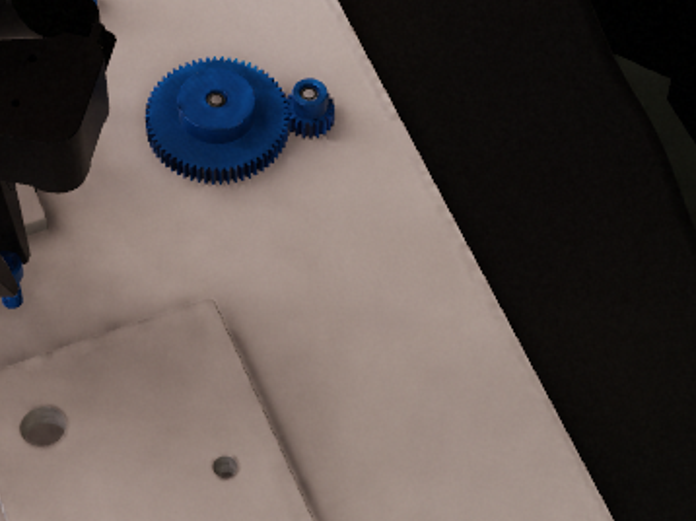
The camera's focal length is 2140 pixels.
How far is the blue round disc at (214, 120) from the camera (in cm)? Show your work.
Real size ≈ 6.2 cm
Edge pixels: (146, 120), (289, 120)
Apparent size = 289 - 146 = 143 px
Depth = focal length * real size / apparent size = 2140 * 6.2 / 143 = 92.8 cm
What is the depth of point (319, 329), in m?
0.89
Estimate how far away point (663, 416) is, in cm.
88.3
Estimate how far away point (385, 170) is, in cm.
93.3
